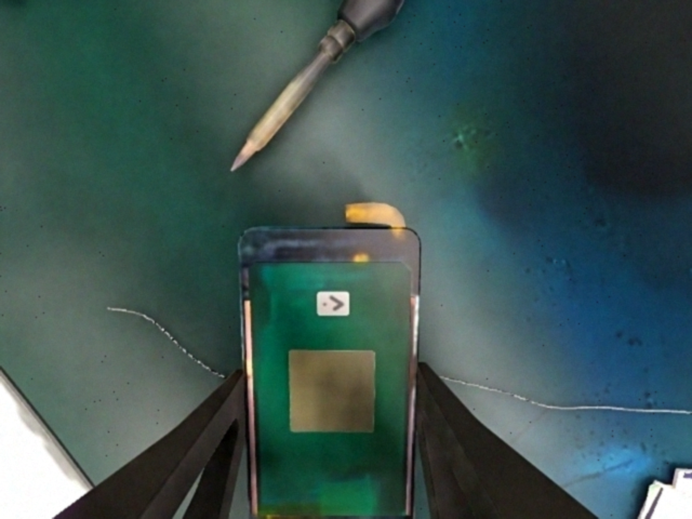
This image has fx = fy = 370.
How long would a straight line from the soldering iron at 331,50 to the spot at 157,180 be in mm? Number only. 92
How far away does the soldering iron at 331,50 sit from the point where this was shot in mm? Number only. 140
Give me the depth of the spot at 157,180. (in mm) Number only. 161
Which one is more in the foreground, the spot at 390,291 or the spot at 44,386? spot at 390,291
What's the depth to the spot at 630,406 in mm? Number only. 175
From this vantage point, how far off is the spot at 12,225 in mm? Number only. 163
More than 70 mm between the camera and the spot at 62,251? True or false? true
